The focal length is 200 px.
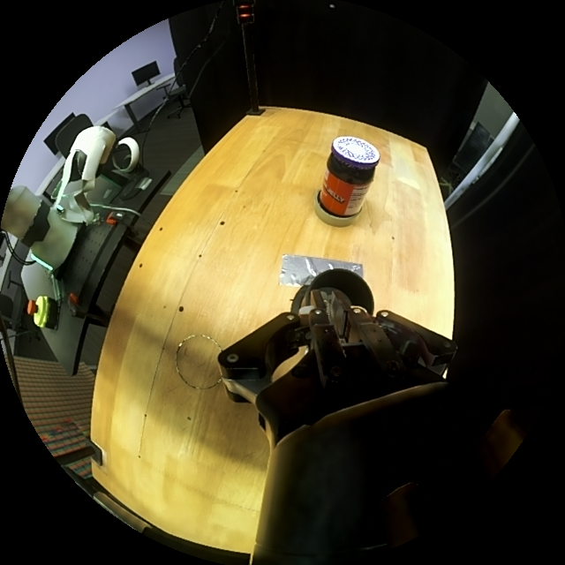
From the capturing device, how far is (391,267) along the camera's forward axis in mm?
289

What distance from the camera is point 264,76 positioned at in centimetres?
39.4

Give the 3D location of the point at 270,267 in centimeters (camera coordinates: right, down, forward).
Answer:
(-1.8, -2.3, 29.3)

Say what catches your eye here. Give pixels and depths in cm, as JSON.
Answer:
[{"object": "tape roll", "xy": [353, 219], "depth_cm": 29.9}, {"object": "vr hand controller", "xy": [132, 164], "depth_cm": 33.5}, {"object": "emergency stop button", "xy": [58, 303], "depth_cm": 29.0}, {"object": "vr headset", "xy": [95, 156], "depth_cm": 22.3}, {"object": "jar", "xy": [341, 177], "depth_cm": 22.4}]

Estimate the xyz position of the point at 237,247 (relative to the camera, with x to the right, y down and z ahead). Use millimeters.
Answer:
(-72, -55, 305)

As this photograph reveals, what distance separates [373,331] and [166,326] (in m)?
0.287

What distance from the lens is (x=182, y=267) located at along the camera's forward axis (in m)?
0.297

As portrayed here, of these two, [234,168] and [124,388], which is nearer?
[124,388]

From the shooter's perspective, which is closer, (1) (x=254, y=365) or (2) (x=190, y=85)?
(1) (x=254, y=365)

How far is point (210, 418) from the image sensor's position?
22.2 cm

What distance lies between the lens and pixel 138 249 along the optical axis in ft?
2.686

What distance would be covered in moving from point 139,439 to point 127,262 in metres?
1.554

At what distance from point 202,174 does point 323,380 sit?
1.490ft

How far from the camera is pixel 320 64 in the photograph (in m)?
0.319

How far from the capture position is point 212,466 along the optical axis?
7.58 inches

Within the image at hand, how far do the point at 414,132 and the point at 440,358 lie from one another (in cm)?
75.7

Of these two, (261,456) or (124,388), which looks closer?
(261,456)

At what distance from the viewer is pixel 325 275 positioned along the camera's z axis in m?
0.227
